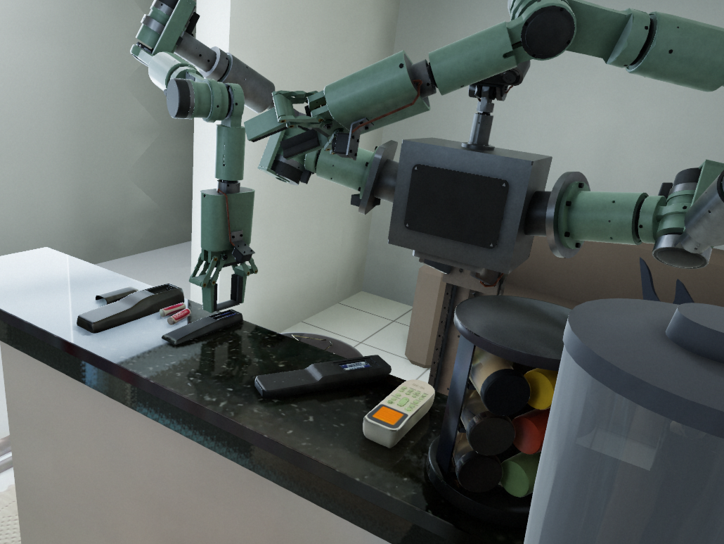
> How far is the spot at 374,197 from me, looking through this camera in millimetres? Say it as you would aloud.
One thousand three hundred fifty millimetres
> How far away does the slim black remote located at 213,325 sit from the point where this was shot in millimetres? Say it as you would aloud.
Nine hundred eighty-two millimetres
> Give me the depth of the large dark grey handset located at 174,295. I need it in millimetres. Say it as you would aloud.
One thousand sixty-one millimetres
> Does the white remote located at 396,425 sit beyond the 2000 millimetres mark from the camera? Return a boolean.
False
